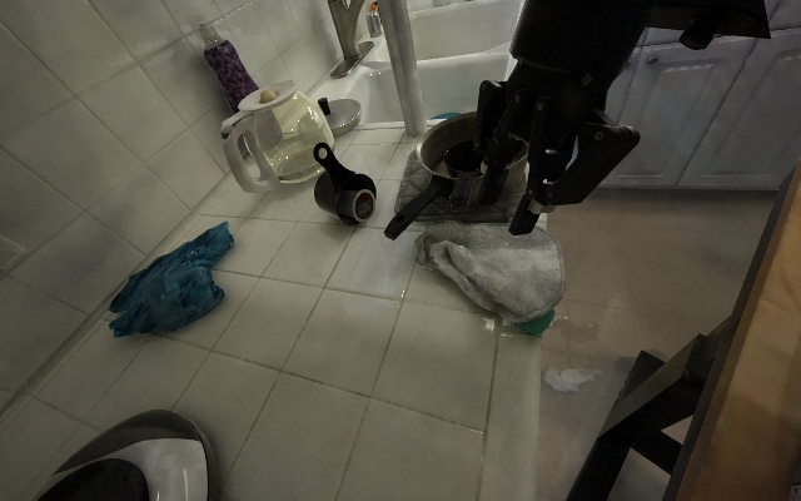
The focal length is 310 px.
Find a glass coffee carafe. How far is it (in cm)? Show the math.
Pixel: (267, 118)
Opposite edges: (225, 157), (325, 117)
Apparent span = sqrt((325 - 225)^2 + (157 - 117)^2) = 108 px
True span: about 18.0 cm
Distance = focal length * true span / apparent span = 310 * 18.0 / 108 = 51.7 cm
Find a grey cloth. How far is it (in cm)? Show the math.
Pixel: (494, 262)
Opposite edges: (435, 225), (563, 296)
Apparent span = sqrt((563 - 435)^2 + (296 - 225)^2) = 146 px
True span: about 16.5 cm
Distance = focal length * true span / apparent span = 310 * 16.5 / 146 = 35.0 cm
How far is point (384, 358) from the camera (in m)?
0.33
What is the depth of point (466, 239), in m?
0.40
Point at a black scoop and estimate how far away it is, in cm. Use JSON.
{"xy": [337, 178], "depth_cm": 41.1}
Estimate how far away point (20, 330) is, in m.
0.40
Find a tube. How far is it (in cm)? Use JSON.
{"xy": [407, 89], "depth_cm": 53.3}
